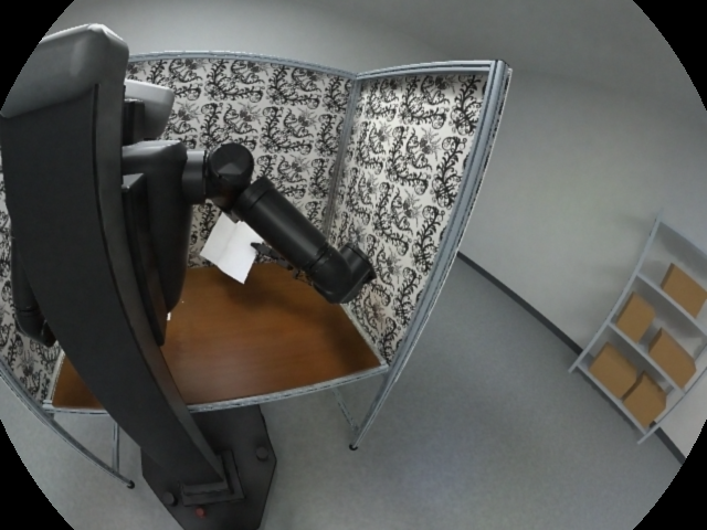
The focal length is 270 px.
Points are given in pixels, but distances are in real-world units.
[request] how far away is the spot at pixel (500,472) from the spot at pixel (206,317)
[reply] 1.778 m
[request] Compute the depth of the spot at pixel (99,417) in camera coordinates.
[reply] 0.817 m
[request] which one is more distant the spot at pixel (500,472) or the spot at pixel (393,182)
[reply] the spot at pixel (500,472)
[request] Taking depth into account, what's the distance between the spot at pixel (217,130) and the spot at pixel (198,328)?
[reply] 0.718 m
